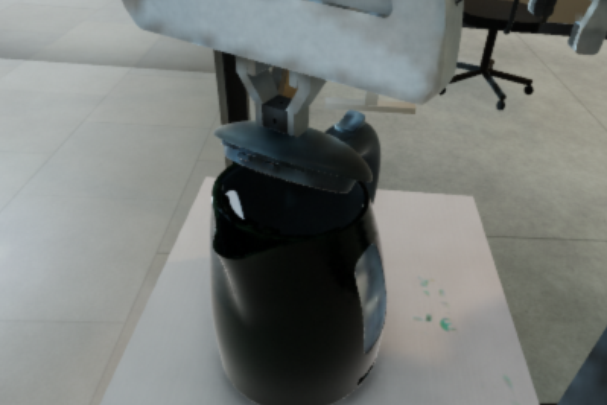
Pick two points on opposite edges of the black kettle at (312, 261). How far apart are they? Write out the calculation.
Real span ≈ 13.2 cm
Opposite edges: (209, 266), (383, 258)
Apparent span = sqrt((383 - 209)^2 + (266 - 258)^2) = 174 px
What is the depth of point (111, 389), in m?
0.43
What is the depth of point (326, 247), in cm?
31.4
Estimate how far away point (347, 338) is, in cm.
37.2
